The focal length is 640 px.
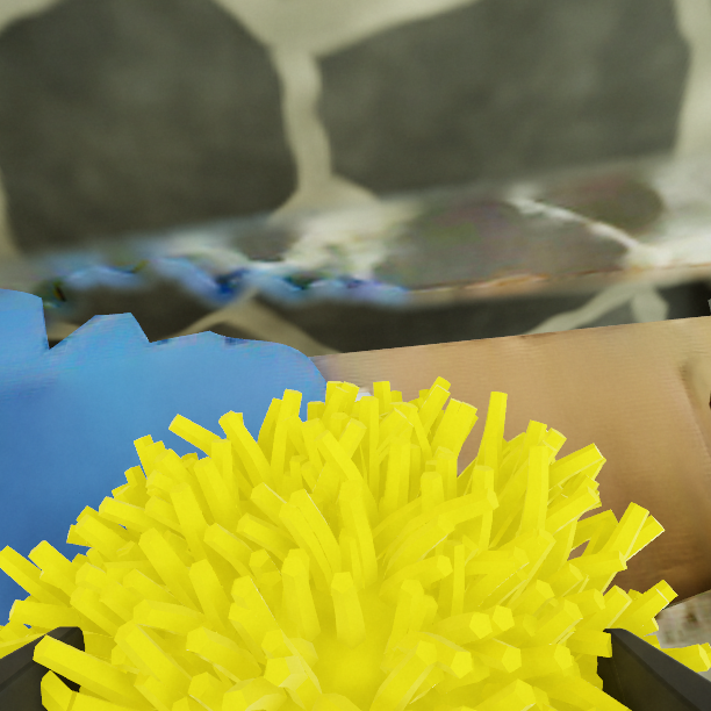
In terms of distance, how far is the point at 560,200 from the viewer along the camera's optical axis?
0.331m

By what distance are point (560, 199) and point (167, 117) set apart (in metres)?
0.195

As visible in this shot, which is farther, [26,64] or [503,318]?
[503,318]

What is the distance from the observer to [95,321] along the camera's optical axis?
8.08 inches

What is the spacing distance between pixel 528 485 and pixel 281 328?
302 millimetres

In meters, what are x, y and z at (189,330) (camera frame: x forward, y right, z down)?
(0.374, -0.097, -0.015)

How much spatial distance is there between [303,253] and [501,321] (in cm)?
13.6

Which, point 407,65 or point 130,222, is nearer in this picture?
point 407,65

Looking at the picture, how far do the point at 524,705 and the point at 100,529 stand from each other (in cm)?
5.5

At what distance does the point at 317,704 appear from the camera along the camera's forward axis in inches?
2.87

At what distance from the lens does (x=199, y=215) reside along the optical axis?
31.4 cm

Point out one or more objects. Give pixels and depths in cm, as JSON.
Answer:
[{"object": "yellow pompom", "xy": [236, 618], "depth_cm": 7.1}]

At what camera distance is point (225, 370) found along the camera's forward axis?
0.627 ft

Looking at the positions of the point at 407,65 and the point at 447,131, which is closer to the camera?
the point at 407,65

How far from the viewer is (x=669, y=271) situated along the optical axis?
380 mm

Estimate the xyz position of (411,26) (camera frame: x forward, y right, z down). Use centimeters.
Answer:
(25.6, 2.2, -13.1)

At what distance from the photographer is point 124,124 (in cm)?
27.4

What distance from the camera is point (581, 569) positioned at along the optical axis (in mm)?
88
